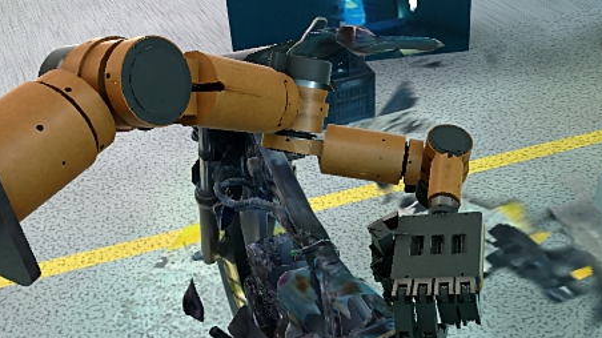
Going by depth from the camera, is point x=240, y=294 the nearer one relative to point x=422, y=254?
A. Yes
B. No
B
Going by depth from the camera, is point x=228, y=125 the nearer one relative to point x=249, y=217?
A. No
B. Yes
B
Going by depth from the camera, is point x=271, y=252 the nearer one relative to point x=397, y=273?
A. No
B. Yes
A
